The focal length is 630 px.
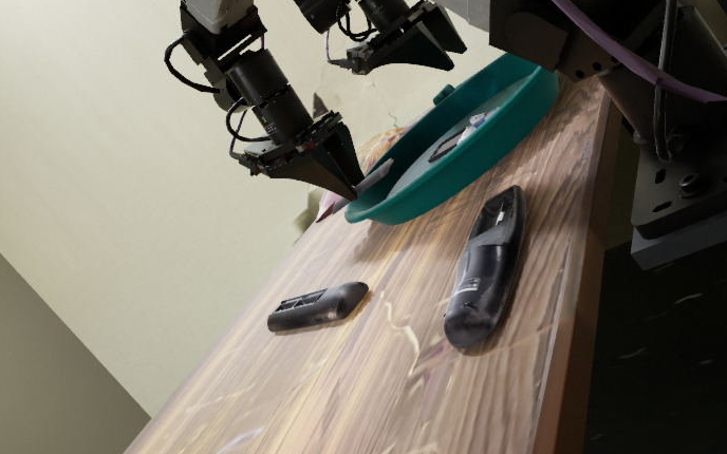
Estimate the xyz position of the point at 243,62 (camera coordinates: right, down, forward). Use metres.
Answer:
(-0.140, -0.192, 0.725)

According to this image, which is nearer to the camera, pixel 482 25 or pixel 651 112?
pixel 651 112

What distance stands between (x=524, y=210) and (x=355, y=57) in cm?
53.5

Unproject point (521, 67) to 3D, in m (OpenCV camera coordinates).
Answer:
(0.219, -0.222, 0.874)

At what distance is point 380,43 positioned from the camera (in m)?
0.927

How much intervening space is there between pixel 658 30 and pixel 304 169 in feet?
1.540

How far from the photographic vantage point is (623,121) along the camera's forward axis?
1157 mm

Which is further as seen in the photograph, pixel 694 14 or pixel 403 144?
pixel 403 144

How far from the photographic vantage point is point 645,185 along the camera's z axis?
35.8cm

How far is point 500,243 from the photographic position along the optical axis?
0.466 meters

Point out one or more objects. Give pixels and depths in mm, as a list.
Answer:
- black remote (473,269): 444 mm

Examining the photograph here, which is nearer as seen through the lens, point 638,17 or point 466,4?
point 638,17

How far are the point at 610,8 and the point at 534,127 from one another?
1.154ft

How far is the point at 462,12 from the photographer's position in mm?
407

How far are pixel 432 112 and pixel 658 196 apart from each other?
2.175 feet

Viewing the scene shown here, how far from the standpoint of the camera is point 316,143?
28.90 inches

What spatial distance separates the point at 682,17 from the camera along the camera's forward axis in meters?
0.353

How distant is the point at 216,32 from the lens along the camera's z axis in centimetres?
68.1
